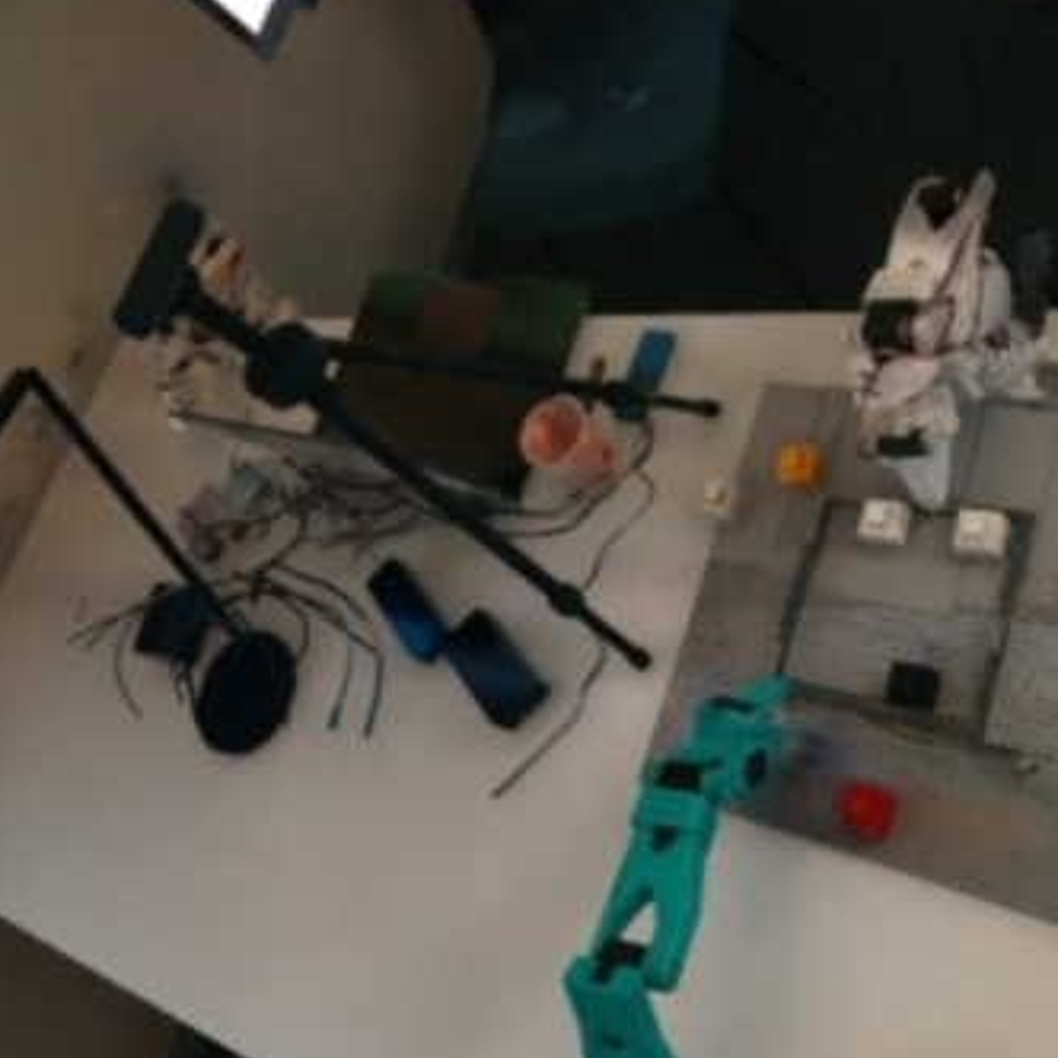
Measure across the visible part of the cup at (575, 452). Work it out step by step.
Physical size ≈ 9.5 cm
Endpoints: (534, 411), (602, 479)
Apparent size = √((602 − 534)² + (479 − 411)²) = 96 px
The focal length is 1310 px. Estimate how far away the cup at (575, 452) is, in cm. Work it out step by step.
Distance from the camera = focal length × physical size / apparent size = 1310 × 9.5 / 96 = 129.6 cm
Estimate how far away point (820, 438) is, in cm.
116.8
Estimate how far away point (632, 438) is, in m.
1.301
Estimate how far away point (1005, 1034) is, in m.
0.877
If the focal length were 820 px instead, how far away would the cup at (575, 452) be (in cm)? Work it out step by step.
Distance from the camera = focal length × physical size / apparent size = 820 × 9.5 / 96 = 81.1 cm
